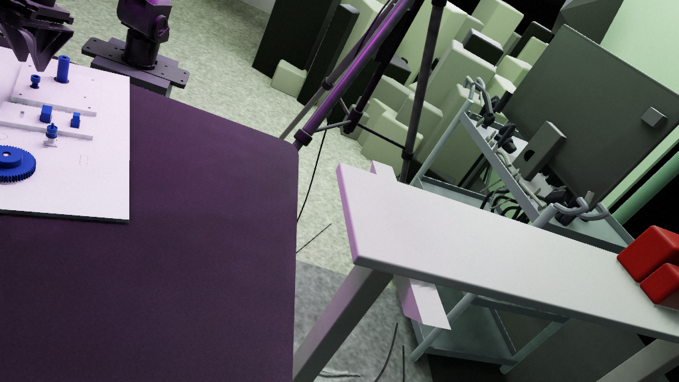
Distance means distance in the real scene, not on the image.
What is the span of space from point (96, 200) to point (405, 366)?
131.7cm

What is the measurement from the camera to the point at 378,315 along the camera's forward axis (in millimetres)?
1735

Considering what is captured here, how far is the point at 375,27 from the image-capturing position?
122.9 centimetres

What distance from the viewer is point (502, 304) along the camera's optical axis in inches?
57.98

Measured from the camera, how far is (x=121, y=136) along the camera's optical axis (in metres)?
0.70

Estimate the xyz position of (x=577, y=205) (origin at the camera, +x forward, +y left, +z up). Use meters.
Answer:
(1.373, -0.741, -0.044)

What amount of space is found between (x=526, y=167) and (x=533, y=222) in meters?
0.27

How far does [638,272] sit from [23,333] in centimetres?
116.5

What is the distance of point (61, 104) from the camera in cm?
68.0

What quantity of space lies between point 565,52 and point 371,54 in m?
0.87

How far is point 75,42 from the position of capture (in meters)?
2.28

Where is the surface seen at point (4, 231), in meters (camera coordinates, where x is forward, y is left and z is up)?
(0.497, 0.376, -0.046)

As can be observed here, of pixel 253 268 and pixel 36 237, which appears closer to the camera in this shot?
pixel 36 237

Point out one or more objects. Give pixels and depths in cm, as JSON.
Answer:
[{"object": "blue cylinder", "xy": [61, 76], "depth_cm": 71.6}, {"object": "stand", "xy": [392, 17], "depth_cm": 100.1}]

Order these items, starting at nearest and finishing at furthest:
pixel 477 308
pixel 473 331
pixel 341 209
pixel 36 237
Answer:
pixel 36 237
pixel 473 331
pixel 477 308
pixel 341 209

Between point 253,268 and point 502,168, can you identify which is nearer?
point 253,268

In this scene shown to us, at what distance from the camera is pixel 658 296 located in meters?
0.97

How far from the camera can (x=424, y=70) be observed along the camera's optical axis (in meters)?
1.20
